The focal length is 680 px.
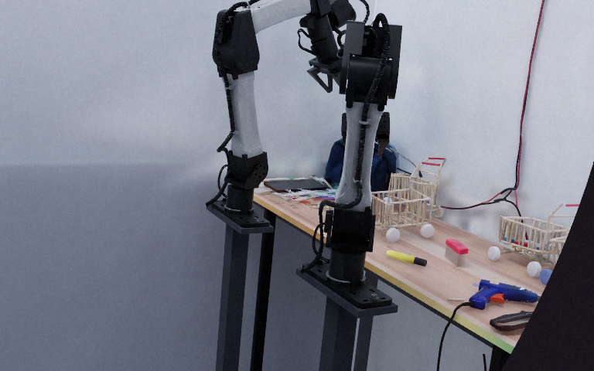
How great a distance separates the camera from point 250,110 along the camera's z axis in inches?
60.40

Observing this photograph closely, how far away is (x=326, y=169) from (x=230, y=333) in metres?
0.599

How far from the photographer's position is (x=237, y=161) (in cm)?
156.9

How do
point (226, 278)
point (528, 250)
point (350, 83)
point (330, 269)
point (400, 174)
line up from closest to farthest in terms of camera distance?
point (350, 83)
point (330, 269)
point (528, 250)
point (226, 278)
point (400, 174)

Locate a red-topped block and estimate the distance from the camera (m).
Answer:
(452,253), 1.420 m

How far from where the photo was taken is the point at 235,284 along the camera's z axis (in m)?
1.626

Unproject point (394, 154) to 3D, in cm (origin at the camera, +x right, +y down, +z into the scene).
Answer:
(26.5, -8.6, 186.8)

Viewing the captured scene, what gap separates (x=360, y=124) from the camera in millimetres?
1114

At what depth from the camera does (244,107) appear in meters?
1.521

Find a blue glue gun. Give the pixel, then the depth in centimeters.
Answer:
(488, 294), 120.5 centimeters

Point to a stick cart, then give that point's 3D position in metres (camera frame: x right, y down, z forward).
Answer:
(377, 205), at (0.184, 0.045, 1.560)

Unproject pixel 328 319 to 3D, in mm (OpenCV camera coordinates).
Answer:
(56, 242, 1231)

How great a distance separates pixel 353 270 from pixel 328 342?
0.494 feet

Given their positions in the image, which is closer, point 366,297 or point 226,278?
point 366,297

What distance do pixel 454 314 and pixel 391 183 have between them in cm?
69.2

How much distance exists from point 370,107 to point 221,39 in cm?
51.5

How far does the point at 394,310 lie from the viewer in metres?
1.149

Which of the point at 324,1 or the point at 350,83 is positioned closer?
the point at 350,83

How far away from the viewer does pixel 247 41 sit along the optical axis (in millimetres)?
1457

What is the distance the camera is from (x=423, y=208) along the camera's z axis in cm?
157.9
